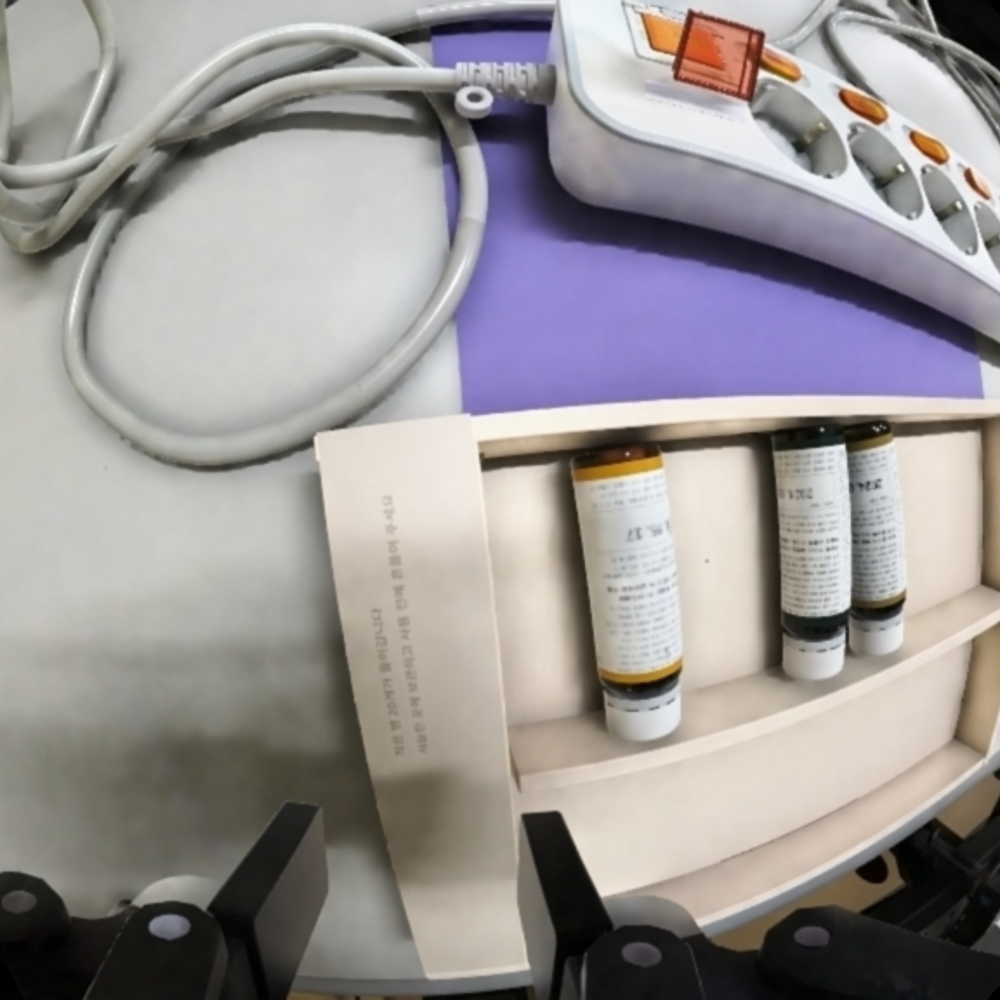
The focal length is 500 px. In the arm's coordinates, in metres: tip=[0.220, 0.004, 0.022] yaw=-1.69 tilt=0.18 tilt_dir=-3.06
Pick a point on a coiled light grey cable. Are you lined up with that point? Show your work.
Coiled light grey cable: pixel (245, 447)
Going straight down, the gripper lands at: (425, 757)
Error right in the picture ~ -0.049 m
Error up in the picture ~ 0.077 m
Picture right, in the arm's axes = (cos(yaw), sin(yaw)) = (cos(-1.69), sin(-1.69)) = (-0.119, -0.993)
Picture up, in the arm's axes = (-sin(yaw), cos(yaw)) = (0.993, -0.119)
Move = error right * picture right + error up * picture up = -0.049 * (-0.119, -0.993) + 0.077 * (0.993, -0.119) = (0.082, 0.039) m
Target = tip + move = (0.220, 0.004) + (0.082, 0.039) = (0.302, 0.043) m
Distance to move = sqrt(0.082**2 + 0.039**2) = 0.091 m
Lined up (within 0.02 m)? 0.091 >= 0.02, so no
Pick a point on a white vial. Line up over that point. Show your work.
White vial: pixel (636, 582)
Going straight down, the gripper lands at: (425, 757)
Error right in the picture ~ 0.050 m
Error up in the picture ~ 0.043 m
Picture right, in the arm's axes = (cos(yaw), sin(yaw)) = (cos(-1.69), sin(-1.69)) = (-0.119, -0.993)
Picture up, in the arm's axes = (-sin(yaw), cos(yaw)) = (0.993, -0.119)
Move = error right * picture right + error up * picture up = 0.050 * (-0.119, -0.993) + 0.043 * (0.993, -0.119) = (0.037, -0.055) m
Target = tip + move = (0.220, 0.004) + (0.037, -0.055) = (0.257, -0.051) m
Distance to move = sqrt(0.037**2 + (-0.055)**2) = 0.066 m
Lined up before the move (within 0.02 m)? 0.066 >= 0.02, so no
